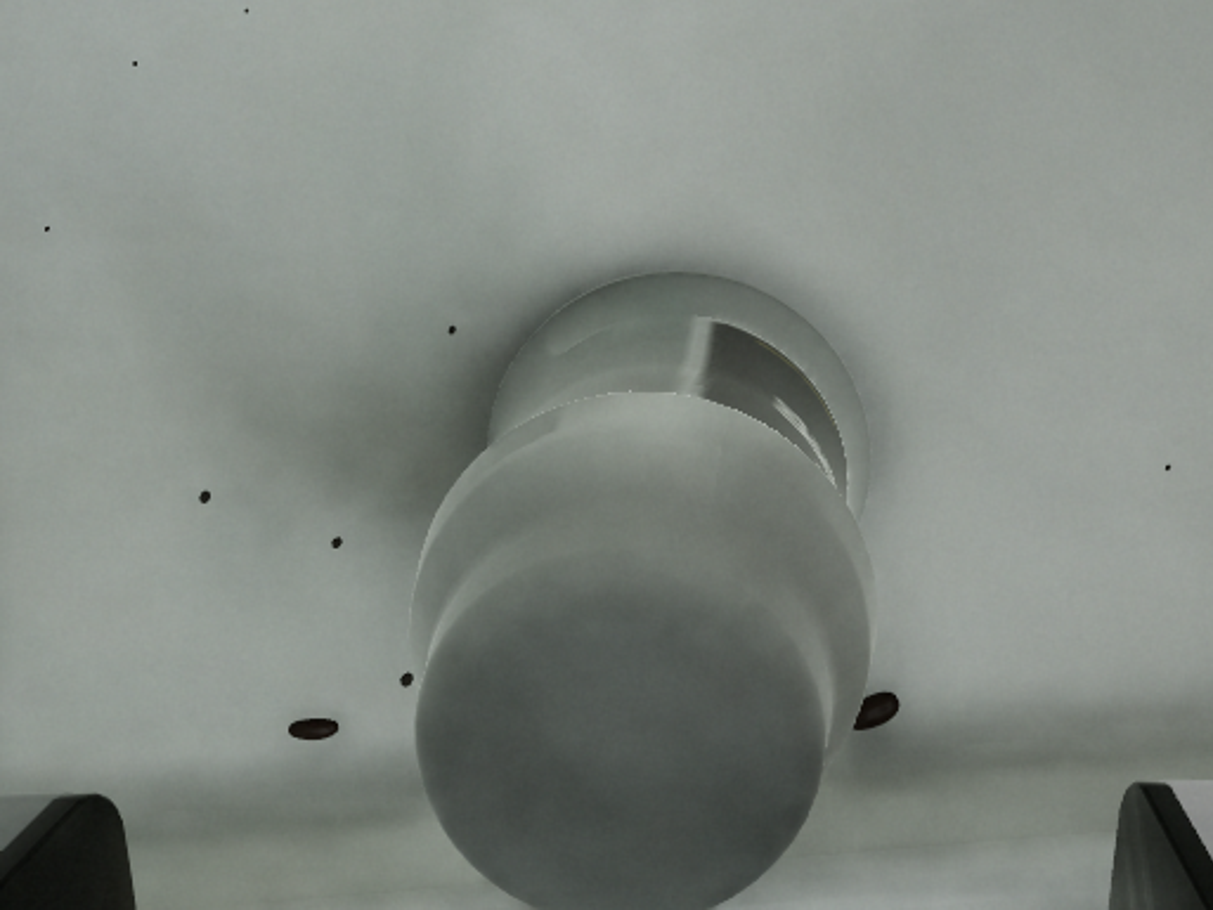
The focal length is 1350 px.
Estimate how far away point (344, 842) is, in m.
0.161
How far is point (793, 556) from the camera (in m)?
0.099
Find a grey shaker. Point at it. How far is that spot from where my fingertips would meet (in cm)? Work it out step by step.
Where the fingertips would meet: at (629, 837), depth ≈ 9.2 cm
Grey shaker: at (717, 504), depth ≈ 9.8 cm
Forward = object depth − fingertip depth = 9.8 − 9.2 = 0.6 cm
Right of the fingertips ≈ 0.6 cm
Down from the fingertips ≈ -2.2 cm
Straight-line distance = √(forward² + right² + down²) = √(0.6² + 0.6² + (-2.2)²) = 2.4 cm
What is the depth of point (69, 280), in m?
0.153
